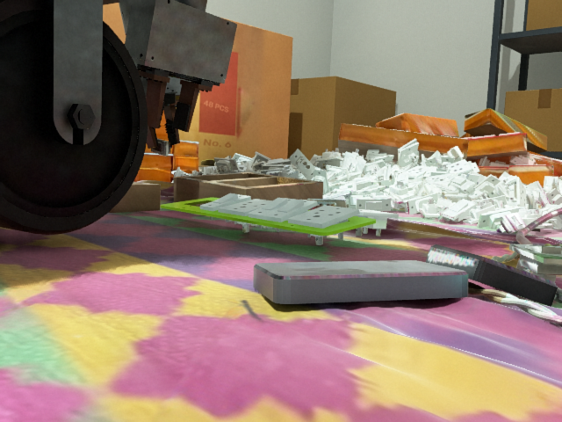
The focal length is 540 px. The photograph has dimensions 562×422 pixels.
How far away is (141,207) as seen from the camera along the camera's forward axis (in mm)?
737

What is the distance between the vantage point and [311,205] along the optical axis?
53.8cm

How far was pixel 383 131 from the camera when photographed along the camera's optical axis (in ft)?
3.67

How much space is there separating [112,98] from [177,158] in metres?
1.03

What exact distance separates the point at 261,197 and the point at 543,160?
0.79 m

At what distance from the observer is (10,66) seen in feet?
1.29

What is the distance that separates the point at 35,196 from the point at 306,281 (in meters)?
0.26

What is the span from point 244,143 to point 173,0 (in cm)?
150.6

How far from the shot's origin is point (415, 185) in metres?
0.94

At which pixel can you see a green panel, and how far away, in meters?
(327, 222), 0.481 meters

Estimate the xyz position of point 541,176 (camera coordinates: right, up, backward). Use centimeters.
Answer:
(49.1, 6.5, -102.8)

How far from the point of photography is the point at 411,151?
1062 millimetres

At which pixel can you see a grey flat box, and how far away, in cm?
(434, 284), 28.7 cm

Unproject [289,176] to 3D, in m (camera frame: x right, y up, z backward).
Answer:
(0.014, 0.056, -0.882)

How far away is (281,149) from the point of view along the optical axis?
2.31 meters

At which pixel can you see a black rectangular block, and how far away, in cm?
(489, 271), 29.5 cm

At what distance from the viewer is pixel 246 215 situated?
0.54 metres

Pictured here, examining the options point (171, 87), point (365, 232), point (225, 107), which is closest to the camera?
point (365, 232)

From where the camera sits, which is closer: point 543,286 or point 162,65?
point 543,286

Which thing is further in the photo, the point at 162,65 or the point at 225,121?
the point at 225,121
